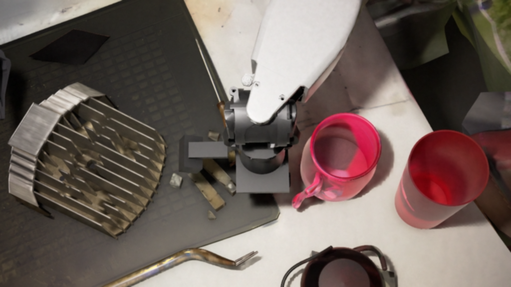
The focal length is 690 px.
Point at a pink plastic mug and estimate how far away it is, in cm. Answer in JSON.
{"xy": [347, 168], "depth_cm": 100.0}
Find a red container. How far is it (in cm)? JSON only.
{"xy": [443, 187], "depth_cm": 97.3}
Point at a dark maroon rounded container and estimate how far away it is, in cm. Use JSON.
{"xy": [348, 268], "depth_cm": 88.0}
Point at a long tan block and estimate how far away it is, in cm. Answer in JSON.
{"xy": [208, 193], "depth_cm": 97.1}
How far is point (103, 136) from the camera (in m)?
0.942
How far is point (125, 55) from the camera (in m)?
1.069
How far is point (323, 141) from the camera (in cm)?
101.4
